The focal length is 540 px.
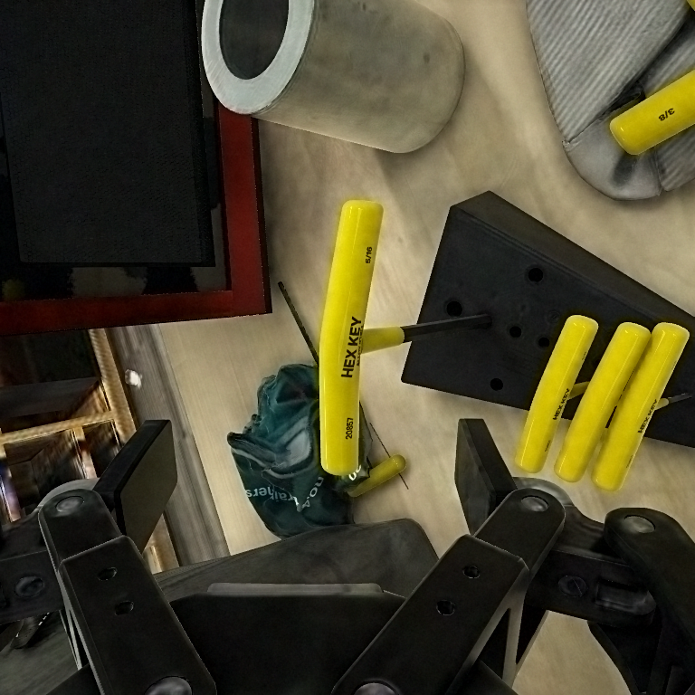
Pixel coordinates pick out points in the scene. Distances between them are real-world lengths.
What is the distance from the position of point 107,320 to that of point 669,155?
0.374 m

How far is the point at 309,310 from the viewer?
52.2cm

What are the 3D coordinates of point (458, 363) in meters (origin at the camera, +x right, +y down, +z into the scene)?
(0.076, 0.011, 0.371)

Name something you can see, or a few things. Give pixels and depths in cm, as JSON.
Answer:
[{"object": "small hex key", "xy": [592, 428], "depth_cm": 23.9}]

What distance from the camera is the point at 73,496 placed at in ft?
0.370

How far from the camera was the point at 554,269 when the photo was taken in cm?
32.7

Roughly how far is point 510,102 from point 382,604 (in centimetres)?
36.5

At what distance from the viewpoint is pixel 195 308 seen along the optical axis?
449 millimetres

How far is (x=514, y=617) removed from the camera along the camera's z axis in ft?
0.299

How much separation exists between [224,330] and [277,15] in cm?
34.5

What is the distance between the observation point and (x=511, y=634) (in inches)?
3.62

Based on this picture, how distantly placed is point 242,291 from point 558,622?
36.0 centimetres

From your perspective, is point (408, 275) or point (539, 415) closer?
point (539, 415)

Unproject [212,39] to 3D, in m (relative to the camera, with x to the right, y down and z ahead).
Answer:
(-0.083, -0.189, 0.334)

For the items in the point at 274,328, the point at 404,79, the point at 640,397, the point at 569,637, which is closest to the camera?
the point at 640,397

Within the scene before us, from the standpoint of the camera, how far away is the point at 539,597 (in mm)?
111

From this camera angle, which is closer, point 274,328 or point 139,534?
point 139,534

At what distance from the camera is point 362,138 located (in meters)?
0.380
